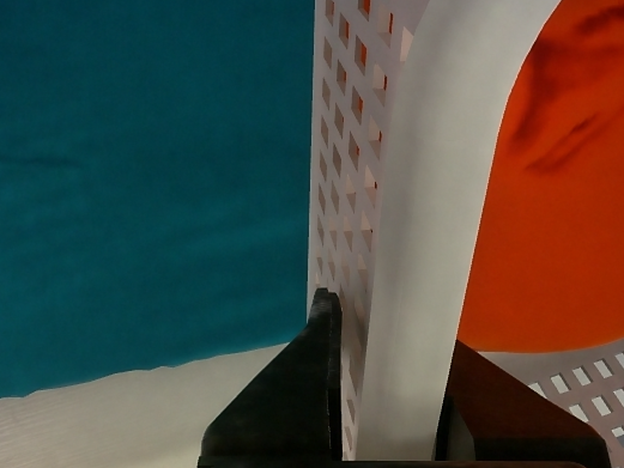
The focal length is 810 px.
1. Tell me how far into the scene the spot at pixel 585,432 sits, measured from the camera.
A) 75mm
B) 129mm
B
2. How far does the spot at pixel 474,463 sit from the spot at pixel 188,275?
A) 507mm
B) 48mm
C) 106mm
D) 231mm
D
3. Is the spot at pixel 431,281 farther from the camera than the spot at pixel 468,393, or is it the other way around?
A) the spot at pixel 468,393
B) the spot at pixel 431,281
A
